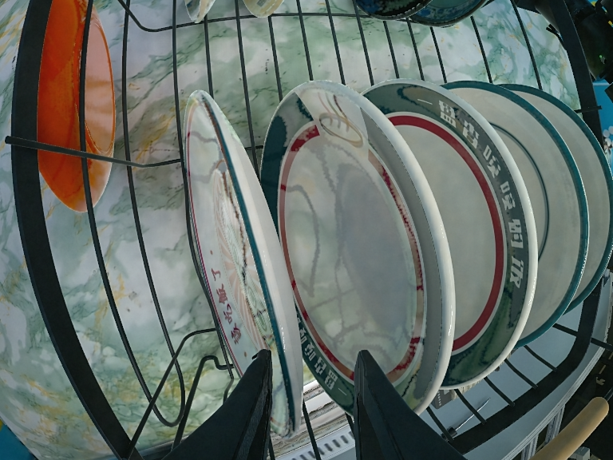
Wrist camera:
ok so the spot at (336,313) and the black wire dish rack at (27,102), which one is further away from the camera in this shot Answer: spot at (336,313)
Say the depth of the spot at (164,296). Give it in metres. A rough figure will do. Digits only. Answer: 0.23
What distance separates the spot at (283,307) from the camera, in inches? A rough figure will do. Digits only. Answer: 3
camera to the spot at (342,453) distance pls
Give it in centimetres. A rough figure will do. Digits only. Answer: 29
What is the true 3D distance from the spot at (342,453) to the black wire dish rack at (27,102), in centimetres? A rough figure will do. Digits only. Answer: 42
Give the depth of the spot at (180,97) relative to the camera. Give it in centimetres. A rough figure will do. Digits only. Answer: 21
